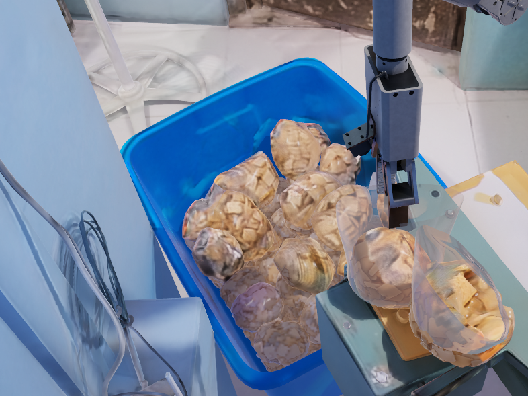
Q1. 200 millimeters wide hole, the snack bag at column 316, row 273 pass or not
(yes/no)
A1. yes

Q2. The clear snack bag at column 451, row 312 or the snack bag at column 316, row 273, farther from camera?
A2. the snack bag

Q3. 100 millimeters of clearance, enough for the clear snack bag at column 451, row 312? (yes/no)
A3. no

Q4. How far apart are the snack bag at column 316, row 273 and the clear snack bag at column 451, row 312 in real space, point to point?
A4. 767 millimeters

